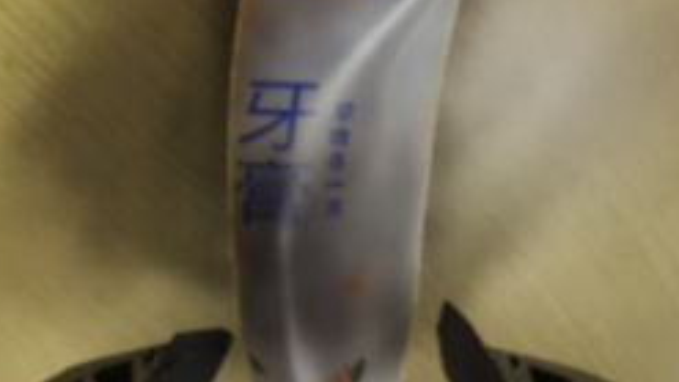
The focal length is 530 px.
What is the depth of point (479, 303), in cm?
14.3
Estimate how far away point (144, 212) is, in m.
0.127
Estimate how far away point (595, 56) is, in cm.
11.5
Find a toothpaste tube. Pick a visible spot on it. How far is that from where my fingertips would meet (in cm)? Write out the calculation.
Where the fingertips would meet: pixel (331, 328), depth: about 12.8 cm
Toothpaste tube: pixel (358, 78), depth: about 9.1 cm
Forward = object depth - fingertip depth = 9.1 - 12.8 = -3.7 cm
Right of the fingertips: about 0.6 cm
Down from the fingertips: about -4.8 cm
Distance = sqrt(forward^2 + right^2 + down^2) = sqrt((-3.7)^2 + 0.6^2 + (-4.8)^2) = 6.1 cm
